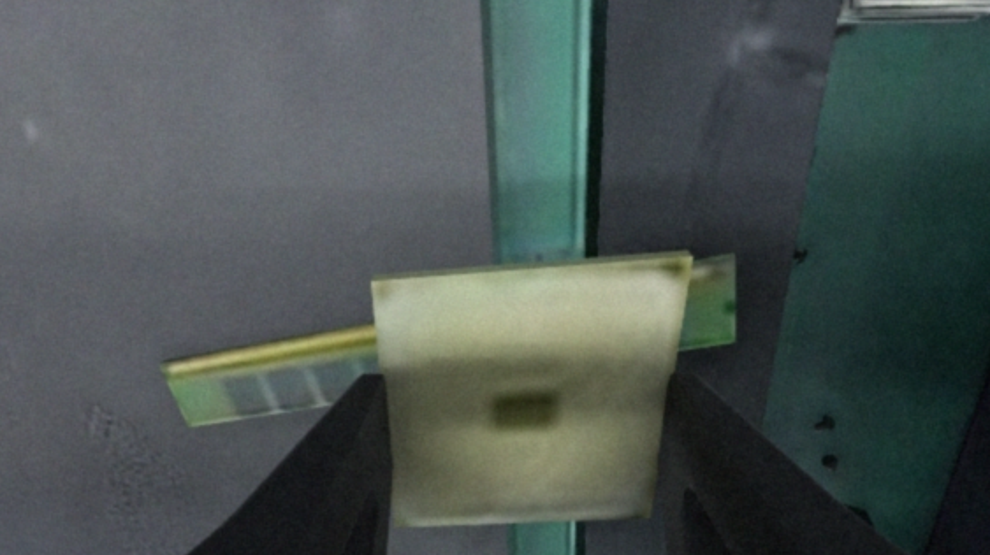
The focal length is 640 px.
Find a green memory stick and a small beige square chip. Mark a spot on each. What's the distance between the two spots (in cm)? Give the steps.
Green memory stick: at (310, 369), depth ≈ 14.5 cm
Small beige square chip: at (542, 389), depth ≈ 8.7 cm
Offset across the image ≈ 4.9 cm
Depth offset = 14.5 − 8.7 = 5.8 cm
Total distance = √(offset across the image² + depth offset²) = √(4.9² + 5.8²) = 7.6 cm
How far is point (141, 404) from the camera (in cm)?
16.2
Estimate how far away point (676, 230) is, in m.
0.126
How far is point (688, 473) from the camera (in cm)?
7.7
